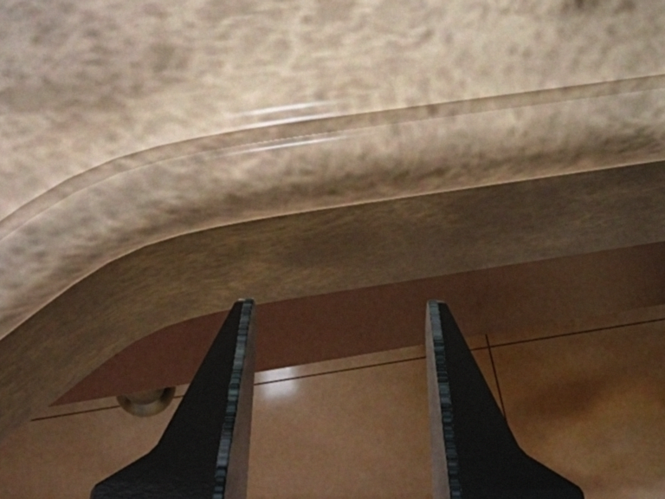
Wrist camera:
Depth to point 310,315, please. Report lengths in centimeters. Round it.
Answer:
72
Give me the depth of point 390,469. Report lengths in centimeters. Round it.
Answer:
103
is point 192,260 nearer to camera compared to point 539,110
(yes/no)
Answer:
No
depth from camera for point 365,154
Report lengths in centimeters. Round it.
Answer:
27
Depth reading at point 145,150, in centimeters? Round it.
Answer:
26
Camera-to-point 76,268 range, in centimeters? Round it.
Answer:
26
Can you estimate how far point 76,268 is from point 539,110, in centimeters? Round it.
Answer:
13
